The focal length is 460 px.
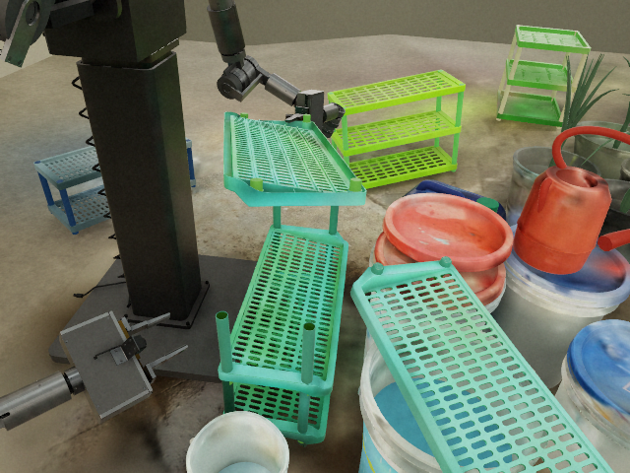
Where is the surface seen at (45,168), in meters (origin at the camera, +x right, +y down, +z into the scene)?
(-0.942, -0.239, 1.625)

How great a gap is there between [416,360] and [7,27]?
758 millimetres

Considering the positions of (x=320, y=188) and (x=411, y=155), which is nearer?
(x=320, y=188)

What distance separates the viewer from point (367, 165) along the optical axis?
2.160m

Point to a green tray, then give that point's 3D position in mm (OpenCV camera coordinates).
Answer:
[240,143], at (-154, -192, 960)

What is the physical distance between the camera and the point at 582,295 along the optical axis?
1018 millimetres

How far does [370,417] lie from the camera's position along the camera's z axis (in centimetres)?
76.9

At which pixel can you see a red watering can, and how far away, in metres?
(565, 216), 0.982 metres

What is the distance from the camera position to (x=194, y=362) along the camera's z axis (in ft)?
3.967

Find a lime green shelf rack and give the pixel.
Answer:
(430, 76)

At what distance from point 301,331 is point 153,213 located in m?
0.451

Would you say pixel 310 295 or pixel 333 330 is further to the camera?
pixel 310 295

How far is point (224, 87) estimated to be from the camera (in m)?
1.418

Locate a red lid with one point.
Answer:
(452, 221)

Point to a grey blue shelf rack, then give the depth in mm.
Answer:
(70, 156), 1730 mm

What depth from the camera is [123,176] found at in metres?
1.060

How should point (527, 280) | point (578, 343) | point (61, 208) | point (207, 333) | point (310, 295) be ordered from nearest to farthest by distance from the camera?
point (578, 343) < point (527, 280) < point (310, 295) < point (207, 333) < point (61, 208)

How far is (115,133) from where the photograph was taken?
3.283ft

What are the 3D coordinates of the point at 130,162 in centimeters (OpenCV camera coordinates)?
(-41.2, -16.6, 103.7)

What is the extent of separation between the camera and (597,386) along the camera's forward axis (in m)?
0.914

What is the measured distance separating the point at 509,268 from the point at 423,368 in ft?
1.449

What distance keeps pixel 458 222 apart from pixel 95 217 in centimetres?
127.6
